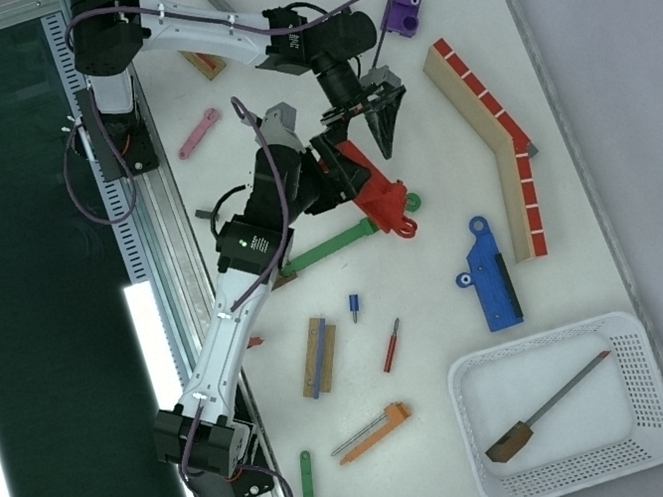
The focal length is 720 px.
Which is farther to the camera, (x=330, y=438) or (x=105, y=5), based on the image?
(x=330, y=438)

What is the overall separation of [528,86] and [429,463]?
723mm

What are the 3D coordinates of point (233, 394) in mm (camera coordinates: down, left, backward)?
(173, 116, -867)

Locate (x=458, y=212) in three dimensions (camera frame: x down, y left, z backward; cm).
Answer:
(-6.7, -23.6, -132.8)

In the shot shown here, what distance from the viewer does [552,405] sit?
1.240 m

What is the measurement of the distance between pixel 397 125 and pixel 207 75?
0.364m

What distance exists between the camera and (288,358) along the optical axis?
130.4cm

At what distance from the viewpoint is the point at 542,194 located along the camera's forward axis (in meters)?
1.328

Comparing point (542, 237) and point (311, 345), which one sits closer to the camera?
point (542, 237)

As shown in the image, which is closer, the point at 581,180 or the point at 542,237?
the point at 542,237

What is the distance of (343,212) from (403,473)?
1.579ft

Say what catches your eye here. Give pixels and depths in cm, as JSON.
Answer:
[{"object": "white plastic basket", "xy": [588, 424], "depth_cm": 126.9}]

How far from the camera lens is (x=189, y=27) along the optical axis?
3.147 feet

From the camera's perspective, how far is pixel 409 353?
129.9 centimetres

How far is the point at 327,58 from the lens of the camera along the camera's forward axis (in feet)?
3.558

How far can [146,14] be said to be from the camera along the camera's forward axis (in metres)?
0.931

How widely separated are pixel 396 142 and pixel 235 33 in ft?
1.460

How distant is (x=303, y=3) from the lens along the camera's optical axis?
1.056 metres
